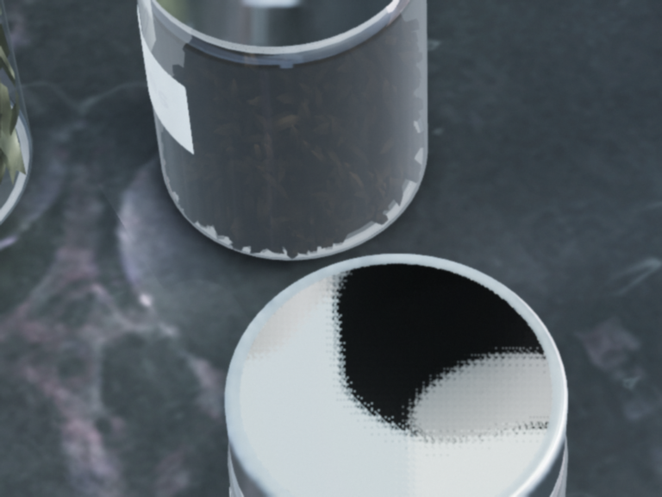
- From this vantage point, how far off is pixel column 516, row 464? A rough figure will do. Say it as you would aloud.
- fifty-six centimetres
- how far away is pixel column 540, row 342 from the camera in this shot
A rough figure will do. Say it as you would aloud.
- fifty-eight centimetres
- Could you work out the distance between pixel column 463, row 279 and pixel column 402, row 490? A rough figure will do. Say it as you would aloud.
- six centimetres
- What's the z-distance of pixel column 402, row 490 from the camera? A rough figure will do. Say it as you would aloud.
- fifty-six centimetres
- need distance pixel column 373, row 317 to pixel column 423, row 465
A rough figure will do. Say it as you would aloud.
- four centimetres
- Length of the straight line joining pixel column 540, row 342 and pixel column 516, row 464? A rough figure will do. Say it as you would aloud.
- three centimetres
